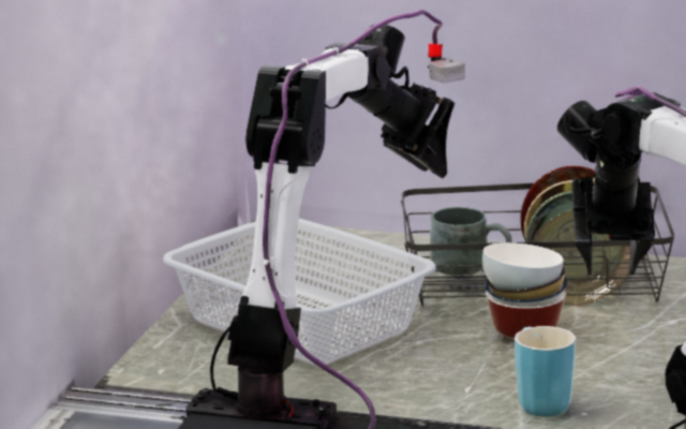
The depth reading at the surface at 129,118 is three hundred seventy-two centimetres.
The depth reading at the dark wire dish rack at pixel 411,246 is three hundred seventy-seven centimetres.
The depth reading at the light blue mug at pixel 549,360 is three hundred forty-one centimetres.
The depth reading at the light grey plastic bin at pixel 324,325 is three hundred fifty-eight centimetres.
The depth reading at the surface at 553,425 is three hundred forty-two centimetres.
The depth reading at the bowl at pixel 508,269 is three hundred sixty-four centimetres.
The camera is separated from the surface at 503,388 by three hundred fifty-four centimetres.
